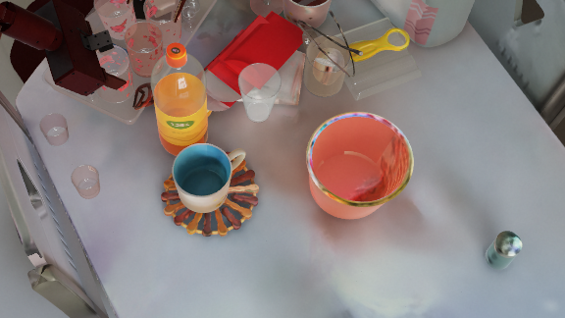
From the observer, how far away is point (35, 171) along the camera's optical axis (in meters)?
1.506

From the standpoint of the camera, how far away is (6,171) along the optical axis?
4.264ft

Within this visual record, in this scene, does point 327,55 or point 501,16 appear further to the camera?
point 501,16

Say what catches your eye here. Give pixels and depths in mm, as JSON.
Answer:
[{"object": "small jar", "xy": [493, 261], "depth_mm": 1453}, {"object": "coral pink round container", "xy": [377, 154], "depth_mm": 1525}, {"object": "clear ribbed package", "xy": [368, 72], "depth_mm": 1612}, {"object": "orange juice bottle", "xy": [189, 121], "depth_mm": 1419}]

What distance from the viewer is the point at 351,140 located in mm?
1523

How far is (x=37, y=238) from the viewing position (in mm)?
1281

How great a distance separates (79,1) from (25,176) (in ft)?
3.301

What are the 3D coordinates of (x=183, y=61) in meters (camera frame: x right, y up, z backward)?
(-0.148, 0.147, -1.314)

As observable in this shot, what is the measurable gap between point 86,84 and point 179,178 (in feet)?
0.732

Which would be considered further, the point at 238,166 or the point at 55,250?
the point at 238,166

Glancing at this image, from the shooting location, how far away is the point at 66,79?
133.0cm

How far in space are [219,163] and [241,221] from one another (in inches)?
4.15

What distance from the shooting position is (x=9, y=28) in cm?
125.1

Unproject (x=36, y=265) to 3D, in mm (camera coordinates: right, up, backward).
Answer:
(-352, -152, -1263)

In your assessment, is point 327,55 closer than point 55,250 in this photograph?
No

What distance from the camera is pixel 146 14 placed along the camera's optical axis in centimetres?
159.5

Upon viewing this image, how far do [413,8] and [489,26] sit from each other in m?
0.214

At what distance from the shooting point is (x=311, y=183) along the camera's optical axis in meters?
1.454
